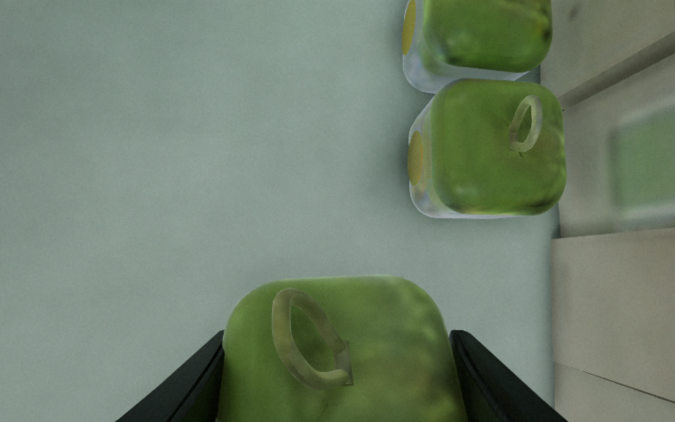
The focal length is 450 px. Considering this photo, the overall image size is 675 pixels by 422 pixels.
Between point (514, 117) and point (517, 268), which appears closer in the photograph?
point (514, 117)

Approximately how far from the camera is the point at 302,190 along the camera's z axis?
17.5cm

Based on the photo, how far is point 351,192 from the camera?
178mm

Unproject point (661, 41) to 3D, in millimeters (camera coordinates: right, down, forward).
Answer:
(98, -51, 137)

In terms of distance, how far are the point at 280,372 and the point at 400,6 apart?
0.542ft

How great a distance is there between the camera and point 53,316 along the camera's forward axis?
15.6 centimetres

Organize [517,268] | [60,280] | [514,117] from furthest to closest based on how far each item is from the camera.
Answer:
1. [517,268]
2. [60,280]
3. [514,117]

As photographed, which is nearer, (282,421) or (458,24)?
(282,421)

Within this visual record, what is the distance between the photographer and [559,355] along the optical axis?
17.8 centimetres

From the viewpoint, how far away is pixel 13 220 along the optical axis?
0.157 meters

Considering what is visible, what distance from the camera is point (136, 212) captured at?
0.164m

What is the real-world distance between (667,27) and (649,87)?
19mm

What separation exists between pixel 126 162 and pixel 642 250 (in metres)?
0.178

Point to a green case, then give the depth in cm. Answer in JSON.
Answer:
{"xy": [503, 144], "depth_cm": 14.2}

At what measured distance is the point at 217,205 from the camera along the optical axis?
16.9 centimetres

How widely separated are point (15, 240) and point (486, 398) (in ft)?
0.535

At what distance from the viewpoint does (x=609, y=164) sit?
16.3 cm

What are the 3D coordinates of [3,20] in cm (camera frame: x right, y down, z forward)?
(-12.4, -7.0, 16.5)
